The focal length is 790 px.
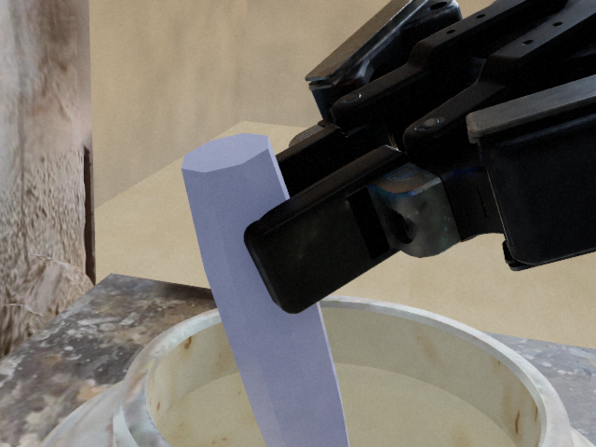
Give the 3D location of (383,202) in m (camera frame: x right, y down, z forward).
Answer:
(0.017, -0.004, 0.162)

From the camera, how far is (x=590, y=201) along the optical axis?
148 mm

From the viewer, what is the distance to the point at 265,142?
0.166 metres

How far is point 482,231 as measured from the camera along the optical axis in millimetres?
163

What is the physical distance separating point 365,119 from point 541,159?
0.185 ft

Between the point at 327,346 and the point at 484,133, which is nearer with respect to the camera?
the point at 484,133

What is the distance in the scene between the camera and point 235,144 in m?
0.169

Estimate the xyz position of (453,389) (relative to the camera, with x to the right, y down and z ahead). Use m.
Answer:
(0.049, 0.052, 0.248)

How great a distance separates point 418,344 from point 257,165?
11.4 centimetres

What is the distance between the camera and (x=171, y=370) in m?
0.226

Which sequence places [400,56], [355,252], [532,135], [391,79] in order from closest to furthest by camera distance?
[532,135] → [355,252] → [391,79] → [400,56]

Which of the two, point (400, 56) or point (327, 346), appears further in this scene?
point (400, 56)

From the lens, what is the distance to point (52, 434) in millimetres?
232

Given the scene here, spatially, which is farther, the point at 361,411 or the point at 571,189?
the point at 361,411

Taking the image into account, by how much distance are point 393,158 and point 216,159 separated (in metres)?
0.037

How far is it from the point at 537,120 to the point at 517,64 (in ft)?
0.084

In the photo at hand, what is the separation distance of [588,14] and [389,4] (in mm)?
78

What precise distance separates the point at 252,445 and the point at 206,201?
16.8 cm

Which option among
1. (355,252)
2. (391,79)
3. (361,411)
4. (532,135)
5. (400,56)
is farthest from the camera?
(361,411)

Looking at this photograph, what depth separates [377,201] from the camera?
16.4cm

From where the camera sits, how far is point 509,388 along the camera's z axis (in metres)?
0.225

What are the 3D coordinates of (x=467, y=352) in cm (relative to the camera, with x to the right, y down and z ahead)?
(5.1, 3.9, 24.0)

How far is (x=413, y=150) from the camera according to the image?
164mm
